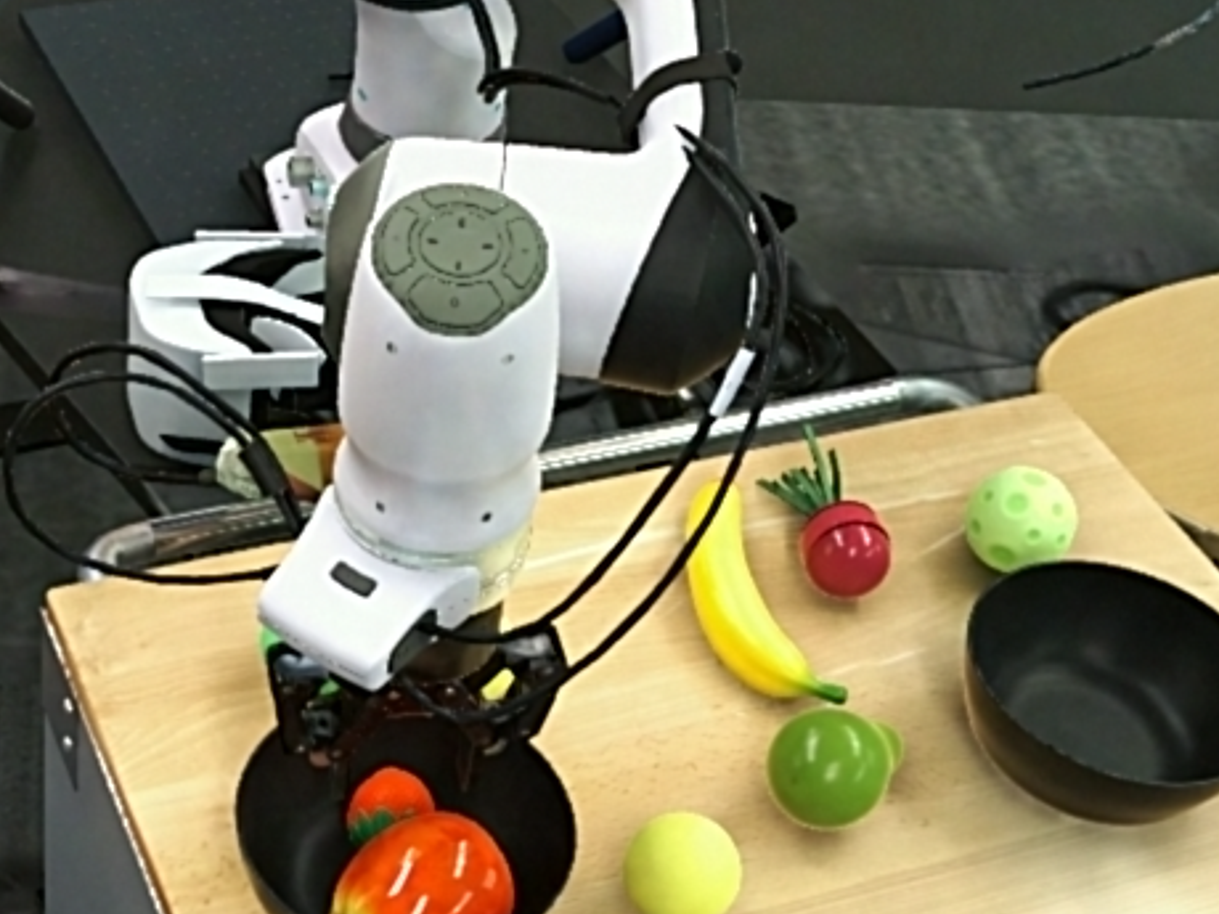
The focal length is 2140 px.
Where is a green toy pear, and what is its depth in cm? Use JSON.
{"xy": [825, 751], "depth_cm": 112.4}
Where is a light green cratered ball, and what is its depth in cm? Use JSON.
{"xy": [1032, 502], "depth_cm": 127.9}
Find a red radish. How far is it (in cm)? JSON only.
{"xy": [849, 573], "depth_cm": 126.0}
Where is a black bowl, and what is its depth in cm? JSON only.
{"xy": [1140, 711], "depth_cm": 124.2}
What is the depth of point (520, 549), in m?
0.918
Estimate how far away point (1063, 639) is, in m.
1.258
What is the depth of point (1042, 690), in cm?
124.8
